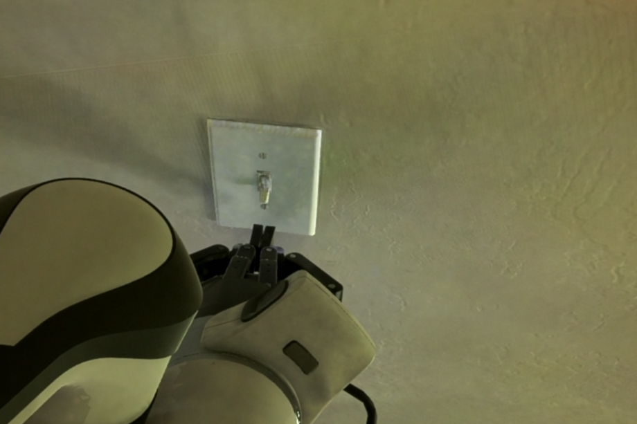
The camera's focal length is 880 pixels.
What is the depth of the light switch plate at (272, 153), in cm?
65.6
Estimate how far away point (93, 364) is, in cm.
33.8
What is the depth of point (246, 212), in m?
0.69
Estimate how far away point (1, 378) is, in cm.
29.2
